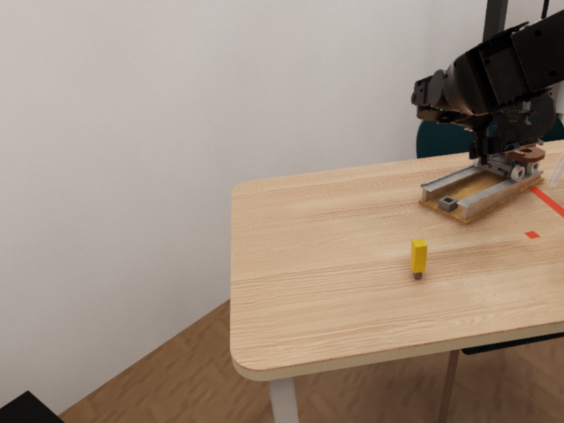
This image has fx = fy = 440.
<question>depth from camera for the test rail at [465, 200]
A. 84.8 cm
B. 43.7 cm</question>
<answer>A</answer>
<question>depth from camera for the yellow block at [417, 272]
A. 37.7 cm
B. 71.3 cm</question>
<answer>B</answer>
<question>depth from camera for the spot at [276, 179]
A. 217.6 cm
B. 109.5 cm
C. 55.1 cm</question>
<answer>B</answer>
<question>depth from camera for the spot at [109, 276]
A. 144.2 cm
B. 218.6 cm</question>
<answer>A</answer>
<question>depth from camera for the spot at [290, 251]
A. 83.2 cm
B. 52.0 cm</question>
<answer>A</answer>
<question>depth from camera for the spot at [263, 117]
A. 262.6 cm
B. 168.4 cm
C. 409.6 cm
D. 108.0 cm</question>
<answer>B</answer>
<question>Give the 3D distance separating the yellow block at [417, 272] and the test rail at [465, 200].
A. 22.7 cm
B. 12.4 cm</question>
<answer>A</answer>
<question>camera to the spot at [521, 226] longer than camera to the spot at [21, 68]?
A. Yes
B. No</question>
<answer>B</answer>
